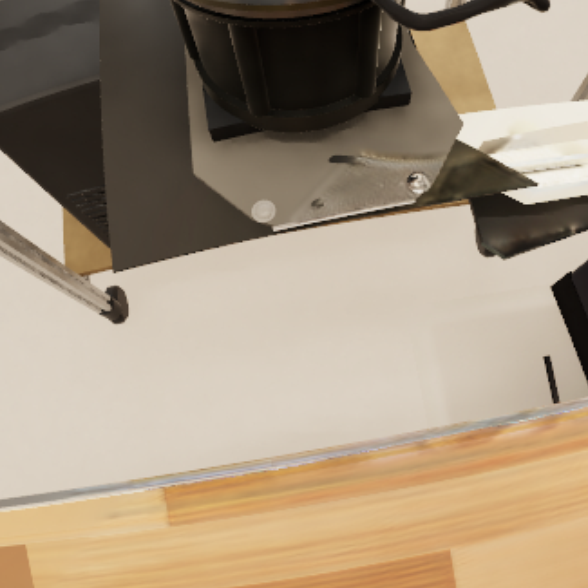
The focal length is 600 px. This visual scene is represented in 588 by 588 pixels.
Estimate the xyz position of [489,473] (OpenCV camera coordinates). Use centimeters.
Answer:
(8.2, 7.4, 23.3)

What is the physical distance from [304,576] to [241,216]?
0.500 feet

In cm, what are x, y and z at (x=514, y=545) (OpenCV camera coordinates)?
(9.3, 10.5, 22.4)

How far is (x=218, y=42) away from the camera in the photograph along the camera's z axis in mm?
201

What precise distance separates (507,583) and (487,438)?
0.06 meters

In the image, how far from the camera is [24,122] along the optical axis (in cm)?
40.2

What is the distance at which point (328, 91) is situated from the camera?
222 millimetres

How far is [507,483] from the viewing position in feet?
0.76

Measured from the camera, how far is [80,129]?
0.43 meters

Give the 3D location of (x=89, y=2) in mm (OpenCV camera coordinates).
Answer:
(-155, -224, 401)

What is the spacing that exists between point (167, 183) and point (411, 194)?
0.340 ft

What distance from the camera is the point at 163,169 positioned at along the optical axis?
256mm

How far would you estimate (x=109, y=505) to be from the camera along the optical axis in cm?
24.3

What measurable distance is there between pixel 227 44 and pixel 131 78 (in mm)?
92

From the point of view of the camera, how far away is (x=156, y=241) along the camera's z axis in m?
0.25

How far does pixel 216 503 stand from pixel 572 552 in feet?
0.52

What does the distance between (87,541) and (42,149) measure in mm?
323

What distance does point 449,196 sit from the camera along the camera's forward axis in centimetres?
24.1
